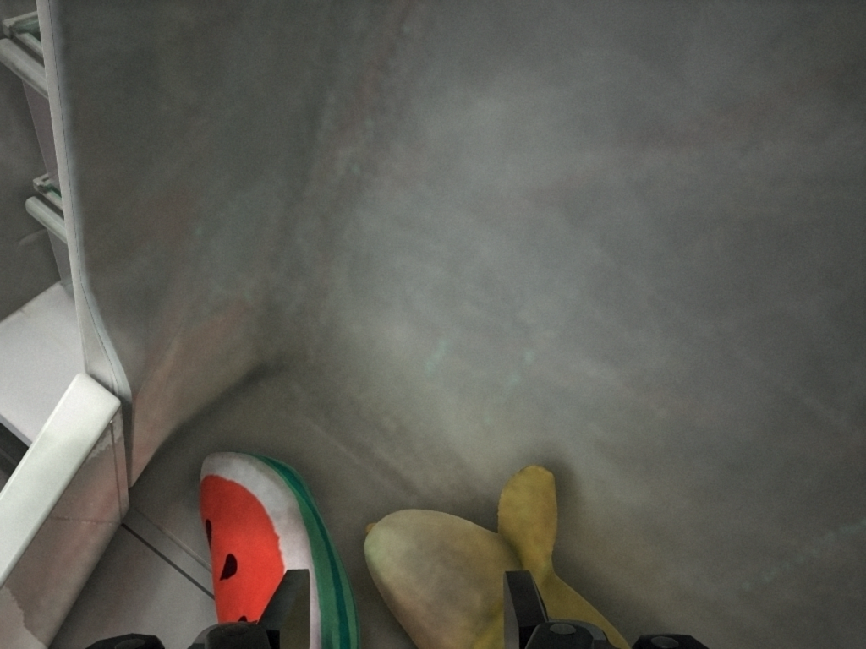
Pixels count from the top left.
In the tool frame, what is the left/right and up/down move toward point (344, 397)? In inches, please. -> left: 1.3 inches / up: 1.8 inches
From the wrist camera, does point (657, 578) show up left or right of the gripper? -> right
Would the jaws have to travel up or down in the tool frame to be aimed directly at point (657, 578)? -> down
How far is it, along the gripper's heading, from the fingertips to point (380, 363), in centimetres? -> 9.0 centimetres
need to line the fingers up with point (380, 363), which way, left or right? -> left
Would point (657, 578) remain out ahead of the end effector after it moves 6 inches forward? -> nope
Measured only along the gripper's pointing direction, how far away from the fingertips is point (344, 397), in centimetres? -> 11.7 centimetres
